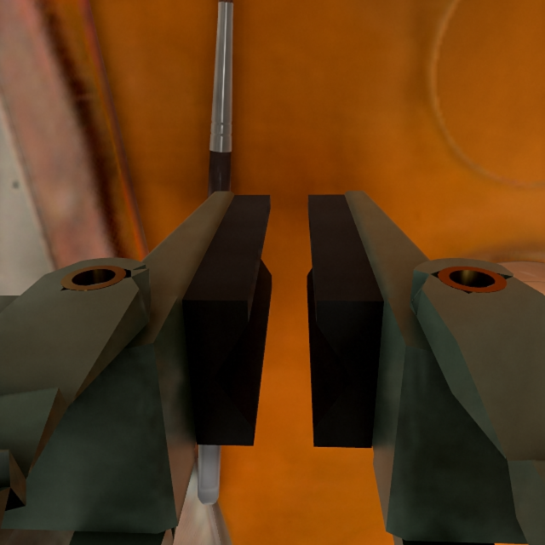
* **the fine brush seen at column 222, row 171 to the spot at pixel column 366, row 92 straight line (inches):** 1.8
* **the spot at pixel column 347, row 268 to the spot at pixel column 176, row 55 straight line (inches):** 3.8
* **the spot at pixel column 49, row 61 to the spot at pixel column 132, row 71 straight line (inches):** 1.1
* **the spot at pixel column 137, row 11 to the spot at pixel column 451, row 115 straight line (inches):** 3.5
* **nearer to lens (the spot at pixel column 347, row 268 / the spot at pixel column 176, row 55):** spot at pixel column 347, row 268
* **the fine brush seen at column 222, row 171 depth estimate (inches):** 5.3
* **the spot at pixel column 366, row 92 depth estimate (inches):** 5.1
* **the spot at pixel column 132, row 71 camera depth (inches):** 5.2
